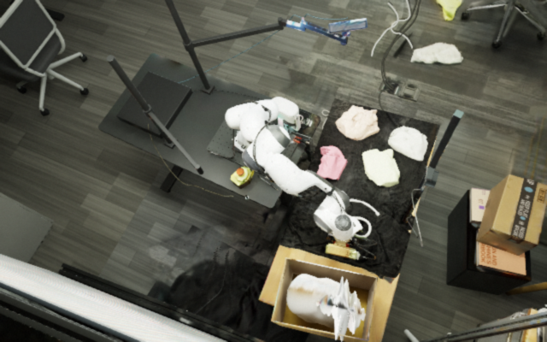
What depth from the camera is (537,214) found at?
224.8cm

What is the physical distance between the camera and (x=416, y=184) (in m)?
2.310

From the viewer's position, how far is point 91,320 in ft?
3.151

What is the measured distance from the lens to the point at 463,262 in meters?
2.550

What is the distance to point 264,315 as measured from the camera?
9.808 ft

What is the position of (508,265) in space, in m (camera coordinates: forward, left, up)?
(2.397, -1.265, -0.507)

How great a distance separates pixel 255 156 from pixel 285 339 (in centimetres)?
160.4

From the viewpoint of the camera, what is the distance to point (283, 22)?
2.238 meters

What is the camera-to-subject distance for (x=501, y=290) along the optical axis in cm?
272.3

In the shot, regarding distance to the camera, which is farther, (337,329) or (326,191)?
(326,191)

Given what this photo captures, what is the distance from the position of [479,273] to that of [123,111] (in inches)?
87.86

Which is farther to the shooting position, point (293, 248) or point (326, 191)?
point (293, 248)

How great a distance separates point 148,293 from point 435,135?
217.9 cm

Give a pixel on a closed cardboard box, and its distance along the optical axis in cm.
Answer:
[509,217], 225.3 cm

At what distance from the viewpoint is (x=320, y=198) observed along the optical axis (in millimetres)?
2334

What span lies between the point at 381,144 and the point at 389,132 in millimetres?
85

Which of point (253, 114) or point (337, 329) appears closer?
point (337, 329)

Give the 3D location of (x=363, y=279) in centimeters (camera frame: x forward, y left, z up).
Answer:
(192.6, -38.9, -46.6)
